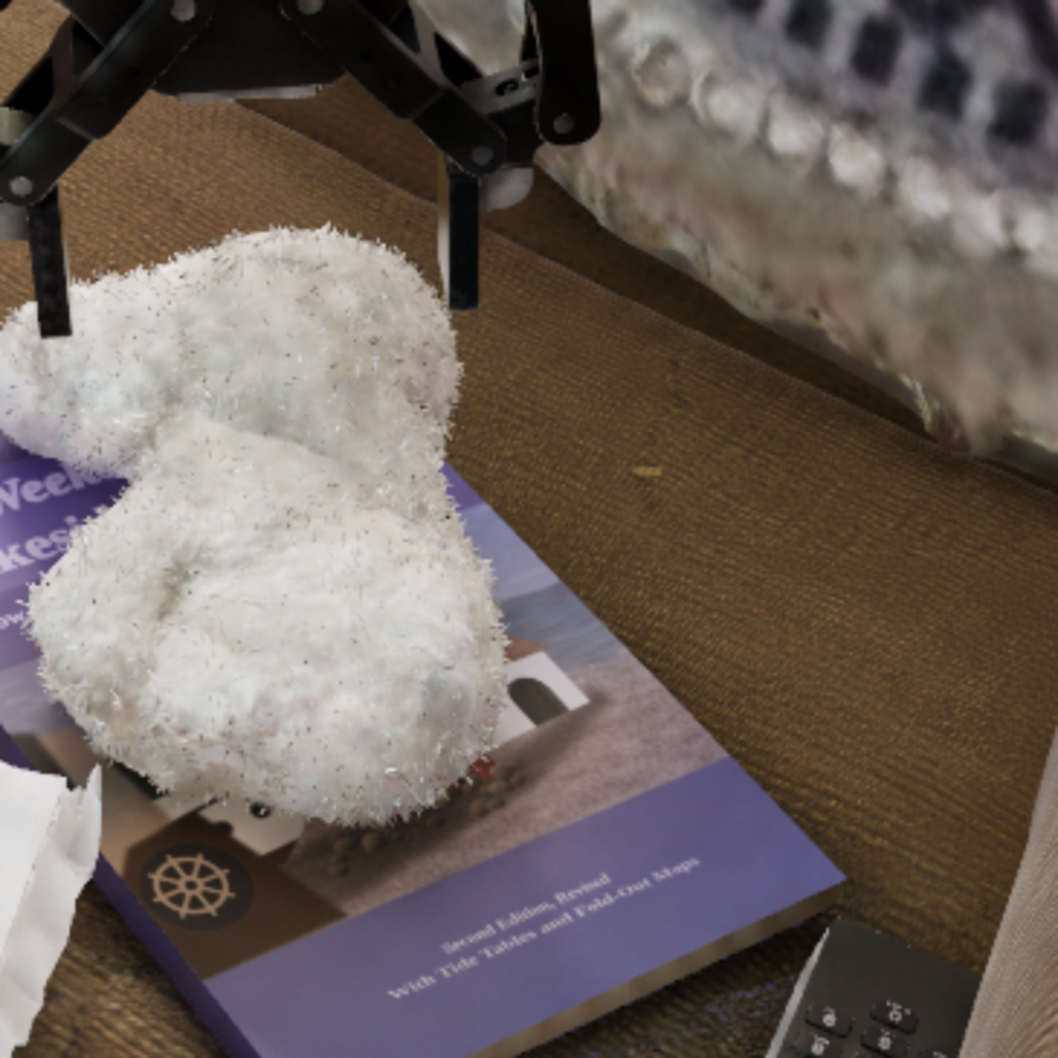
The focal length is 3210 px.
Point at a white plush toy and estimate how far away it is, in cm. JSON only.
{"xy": [320, 407], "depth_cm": 75.2}
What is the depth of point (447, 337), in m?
0.797
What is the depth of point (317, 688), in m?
0.702
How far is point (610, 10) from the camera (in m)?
0.921
